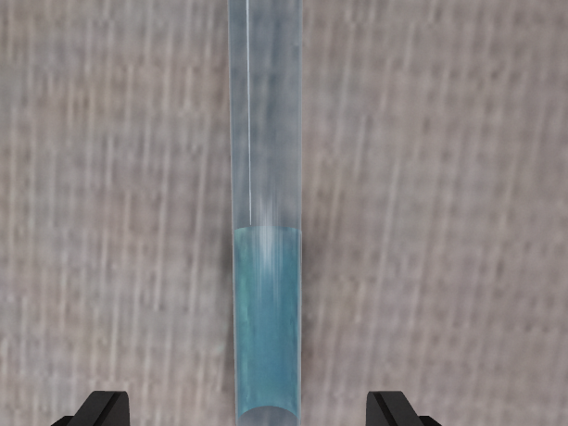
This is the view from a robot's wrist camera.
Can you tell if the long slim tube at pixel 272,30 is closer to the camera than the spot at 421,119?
Yes
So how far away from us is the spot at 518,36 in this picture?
It's 17.3 centimetres away.
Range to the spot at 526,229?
About 18.4 centimetres.
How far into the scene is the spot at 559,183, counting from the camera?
About 18.2 centimetres from the camera.
